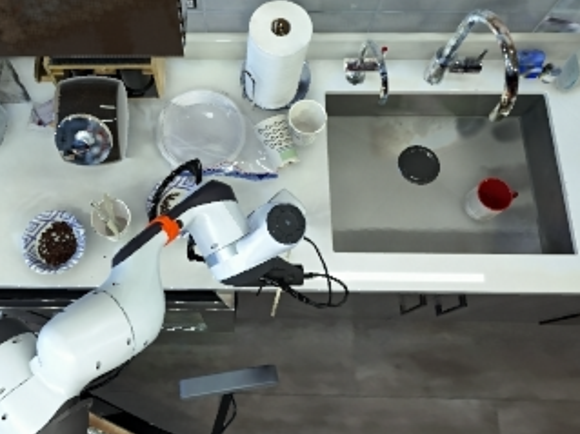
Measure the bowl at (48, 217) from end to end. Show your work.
Physical size ≈ 15.0 cm
Edges: (21, 242), (85, 242)
Apparent size = 85 − 21 = 64 px
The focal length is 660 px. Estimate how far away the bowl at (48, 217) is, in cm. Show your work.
Depth = focal length × physical size ÷ apparent size = 660 × 15.0 ÷ 64 = 154.7 cm
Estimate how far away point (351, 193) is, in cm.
177.6
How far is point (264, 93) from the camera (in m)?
1.57
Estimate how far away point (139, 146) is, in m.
1.67
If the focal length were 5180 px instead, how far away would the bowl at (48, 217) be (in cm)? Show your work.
Depth = focal length × physical size ÷ apparent size = 5180 × 15.0 ÷ 64 = 1214.1 cm
